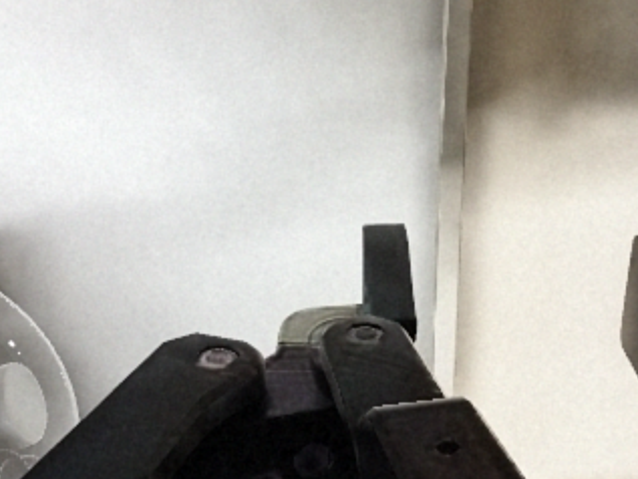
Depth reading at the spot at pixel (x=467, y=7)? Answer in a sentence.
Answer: The depth of the spot at pixel (x=467, y=7) is 8 inches.
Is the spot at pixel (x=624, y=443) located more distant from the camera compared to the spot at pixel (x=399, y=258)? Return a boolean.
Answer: True
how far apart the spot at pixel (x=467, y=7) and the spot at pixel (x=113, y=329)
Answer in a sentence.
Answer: The actual distance between the spot at pixel (x=467, y=7) and the spot at pixel (x=113, y=329) is close to 5 inches.
